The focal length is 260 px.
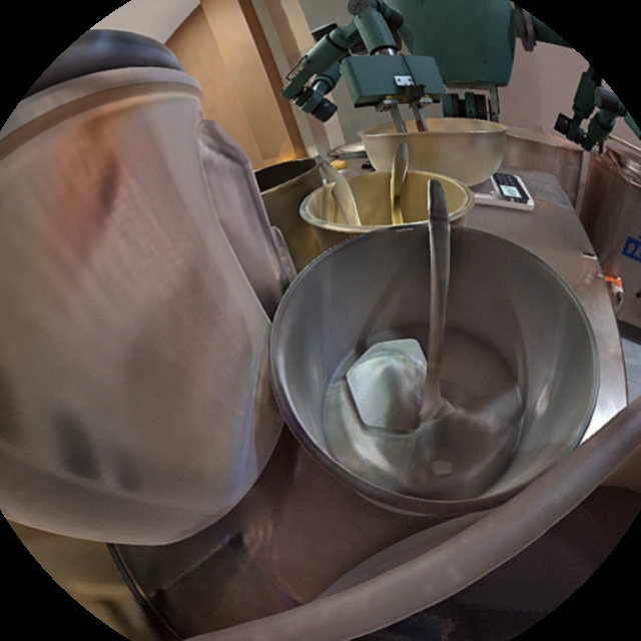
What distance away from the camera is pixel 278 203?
0.20m

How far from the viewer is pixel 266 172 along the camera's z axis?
297 mm

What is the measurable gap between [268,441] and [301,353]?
4.7 centimetres

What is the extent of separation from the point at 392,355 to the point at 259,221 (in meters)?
0.10

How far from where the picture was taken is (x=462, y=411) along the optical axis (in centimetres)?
12.6

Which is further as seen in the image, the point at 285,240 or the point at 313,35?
the point at 313,35

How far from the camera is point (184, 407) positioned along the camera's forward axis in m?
0.07

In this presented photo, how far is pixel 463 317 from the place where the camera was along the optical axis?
154 mm

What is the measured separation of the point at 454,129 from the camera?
1.033ft

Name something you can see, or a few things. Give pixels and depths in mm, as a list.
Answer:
- metal spoon (396, 174): 209 mm

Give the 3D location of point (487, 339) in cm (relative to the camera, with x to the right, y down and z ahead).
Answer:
(11.1, 1.2, 14.6)

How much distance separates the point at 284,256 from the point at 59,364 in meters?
0.11

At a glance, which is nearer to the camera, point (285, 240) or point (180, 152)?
point (180, 152)

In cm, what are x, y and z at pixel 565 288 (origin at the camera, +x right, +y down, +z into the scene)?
(10.7, -1.4, 7.5)

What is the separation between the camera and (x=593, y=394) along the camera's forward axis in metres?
0.05

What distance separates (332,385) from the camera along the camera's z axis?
163 mm

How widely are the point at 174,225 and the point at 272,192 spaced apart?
0.514 feet

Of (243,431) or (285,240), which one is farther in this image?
(285,240)
